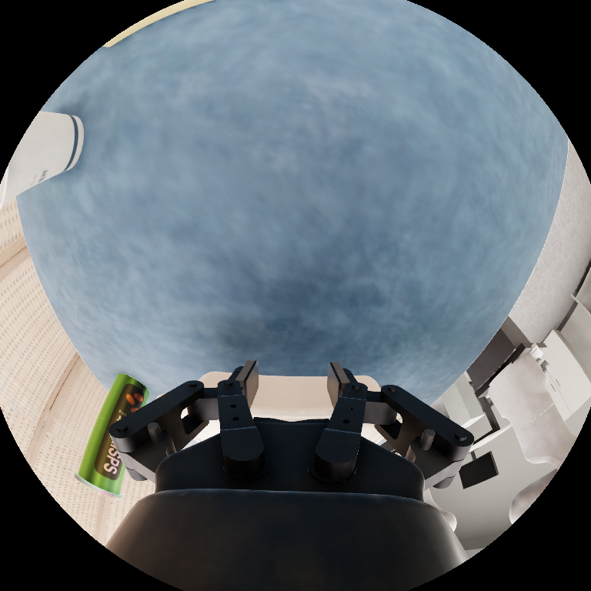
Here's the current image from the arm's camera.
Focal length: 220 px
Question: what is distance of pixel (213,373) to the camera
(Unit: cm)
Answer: 16 centimetres from the camera.

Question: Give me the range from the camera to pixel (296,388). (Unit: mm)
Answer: 153 millimetres from the camera.

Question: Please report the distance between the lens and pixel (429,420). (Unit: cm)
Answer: The camera is 7 centimetres from pixel (429,420).

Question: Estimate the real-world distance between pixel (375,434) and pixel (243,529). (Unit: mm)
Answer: About 186 millimetres apart.

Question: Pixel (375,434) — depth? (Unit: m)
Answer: Its depth is about 0.15 metres.

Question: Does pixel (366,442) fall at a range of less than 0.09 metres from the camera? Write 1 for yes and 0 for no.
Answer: 1

